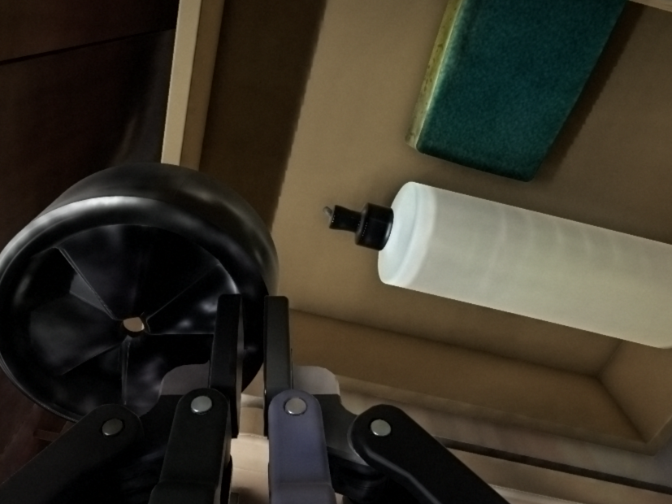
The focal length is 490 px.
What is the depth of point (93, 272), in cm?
14.5
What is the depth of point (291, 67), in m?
0.28
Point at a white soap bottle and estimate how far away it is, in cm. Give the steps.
Position in the image: (566, 282)
Edge pixels: (528, 316), (551, 215)
Span in pixels = sqrt((551 - 528)**2 + (316 - 215)**2) = 104 px
Physical span ~ 5.9 cm
Depth = focal length * physical span / span in pixels = 490 * 5.9 / 104 = 27.8 cm
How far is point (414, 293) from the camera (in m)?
0.35
